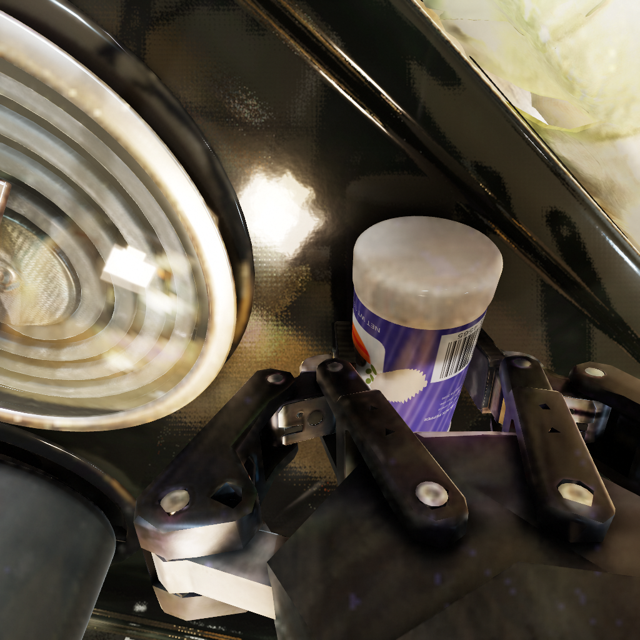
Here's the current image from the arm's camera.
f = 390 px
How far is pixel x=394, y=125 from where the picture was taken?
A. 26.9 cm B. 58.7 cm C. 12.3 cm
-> C
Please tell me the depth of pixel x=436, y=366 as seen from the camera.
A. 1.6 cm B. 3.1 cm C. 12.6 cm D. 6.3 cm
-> C
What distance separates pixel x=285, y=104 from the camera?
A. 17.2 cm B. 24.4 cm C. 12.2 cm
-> C
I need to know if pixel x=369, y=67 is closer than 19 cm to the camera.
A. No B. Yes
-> B
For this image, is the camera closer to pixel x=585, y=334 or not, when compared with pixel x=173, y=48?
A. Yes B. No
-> B
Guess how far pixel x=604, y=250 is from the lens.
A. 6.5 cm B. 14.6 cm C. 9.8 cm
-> B
